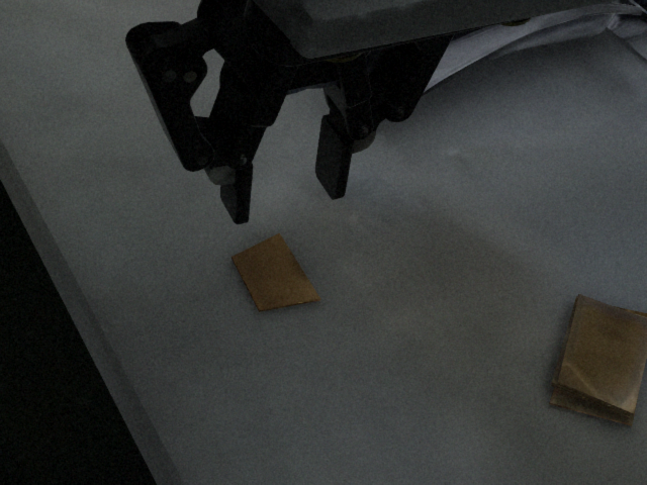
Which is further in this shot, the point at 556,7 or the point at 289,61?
the point at 556,7

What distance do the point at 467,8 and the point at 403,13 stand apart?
0.075 feet

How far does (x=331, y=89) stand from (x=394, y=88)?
0.032 meters

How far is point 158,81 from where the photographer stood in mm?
345

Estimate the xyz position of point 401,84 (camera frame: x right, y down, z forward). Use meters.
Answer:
(0.034, -0.069, 0.412)

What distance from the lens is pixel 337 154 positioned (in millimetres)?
431

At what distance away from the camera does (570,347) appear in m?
0.475

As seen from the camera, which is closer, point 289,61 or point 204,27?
point 289,61

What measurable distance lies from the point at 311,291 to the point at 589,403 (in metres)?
0.149

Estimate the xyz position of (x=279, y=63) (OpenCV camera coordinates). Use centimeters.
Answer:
(-1.3, -5.2, 27.2)

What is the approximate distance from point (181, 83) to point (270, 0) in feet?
0.330

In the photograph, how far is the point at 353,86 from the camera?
0.388 metres

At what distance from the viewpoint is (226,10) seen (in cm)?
34.3

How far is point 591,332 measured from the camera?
0.483 metres

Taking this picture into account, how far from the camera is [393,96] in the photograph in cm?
41.5

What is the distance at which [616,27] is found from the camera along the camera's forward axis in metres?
0.700

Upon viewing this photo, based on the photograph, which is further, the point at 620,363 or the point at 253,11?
the point at 620,363
